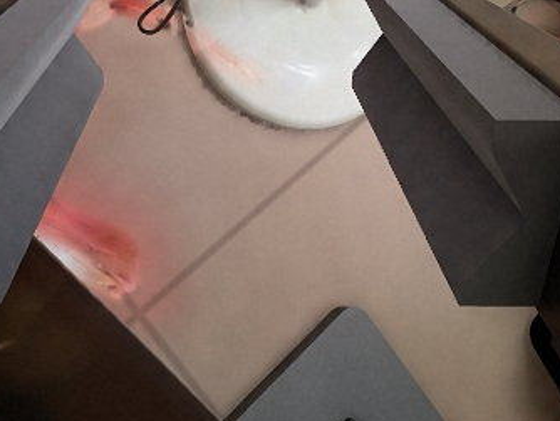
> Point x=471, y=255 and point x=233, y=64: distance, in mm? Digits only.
892
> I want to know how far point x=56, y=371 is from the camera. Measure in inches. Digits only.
16.6
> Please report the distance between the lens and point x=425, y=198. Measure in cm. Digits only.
7.8
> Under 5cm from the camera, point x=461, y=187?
no
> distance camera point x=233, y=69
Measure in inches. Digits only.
36.6
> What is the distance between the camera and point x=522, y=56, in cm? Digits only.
7.0
